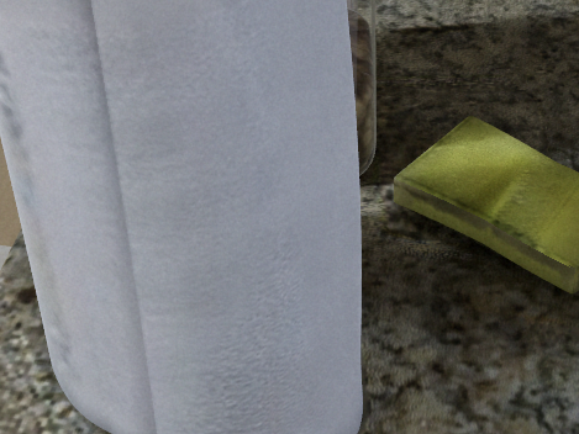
(1) What depth does the camera see pixel 9,377 at?
Solution: around 29.4 inches
(2) What's the camera's distance to the yellow green sponge seen at 537,228?
Solution: around 30.8 inches
(3) Taking depth into account, what's the distance between the white paper towel roll seen at 226,102 and the yellow green sponge seen at 537,228?
Solution: around 10.3 inches
(4) distance camera the white paper towel roll seen at 226,102
Solution: around 22.5 inches
(5) Which is further into the scene, pixel 342,361 or pixel 420,65?
Solution: pixel 420,65
(6) Tell me the distance between the camera and pixel 196,45.
Solution: around 21.9 inches
